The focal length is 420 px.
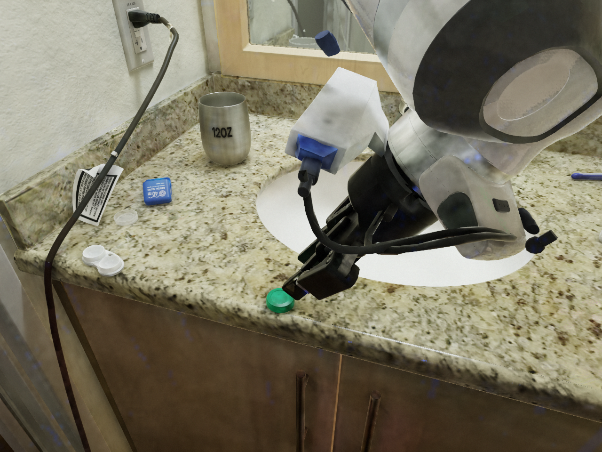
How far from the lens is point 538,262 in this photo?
20.87 inches

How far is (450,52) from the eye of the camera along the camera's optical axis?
17.2 cm

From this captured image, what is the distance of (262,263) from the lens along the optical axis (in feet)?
1.727

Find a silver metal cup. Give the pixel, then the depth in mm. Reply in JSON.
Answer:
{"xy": [217, 145], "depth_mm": 703}

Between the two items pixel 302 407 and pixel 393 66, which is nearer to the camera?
pixel 393 66

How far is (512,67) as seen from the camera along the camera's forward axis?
0.171 m

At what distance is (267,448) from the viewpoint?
69.7cm

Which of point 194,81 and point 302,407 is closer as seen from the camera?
point 302,407

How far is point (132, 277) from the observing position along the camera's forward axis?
50.6cm

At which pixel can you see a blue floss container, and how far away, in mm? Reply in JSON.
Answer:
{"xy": [150, 189], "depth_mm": 631}

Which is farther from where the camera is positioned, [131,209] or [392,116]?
[392,116]

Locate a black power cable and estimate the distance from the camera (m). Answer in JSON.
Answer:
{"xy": [144, 16], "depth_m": 0.655}

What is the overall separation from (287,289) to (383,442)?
0.317m

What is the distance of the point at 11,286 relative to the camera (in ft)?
1.767

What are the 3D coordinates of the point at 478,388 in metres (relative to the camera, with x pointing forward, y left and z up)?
(0.416, -0.177, -0.163)

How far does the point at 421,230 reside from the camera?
33.6 cm

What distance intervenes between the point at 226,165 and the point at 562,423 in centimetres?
60.0

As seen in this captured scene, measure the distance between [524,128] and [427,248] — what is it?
7.7 cm

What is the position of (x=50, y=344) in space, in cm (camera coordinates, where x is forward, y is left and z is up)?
(62.0, 37.3, -17.6)

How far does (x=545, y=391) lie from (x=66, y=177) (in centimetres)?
63.2
